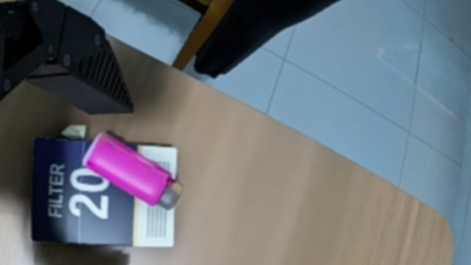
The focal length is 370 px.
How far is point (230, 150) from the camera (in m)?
0.250
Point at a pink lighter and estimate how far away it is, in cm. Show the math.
Pixel: (111, 167)
Endpoints: (89, 146), (177, 200)
Apparent span = √((177 - 89)² + (200 - 146)²) = 103 px
Physical span ≈ 5.6 cm
Distance = focal length · physical span / apparent span = 370 · 5.6 / 103 = 20.1 cm
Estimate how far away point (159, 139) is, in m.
0.230
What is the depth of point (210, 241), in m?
0.235
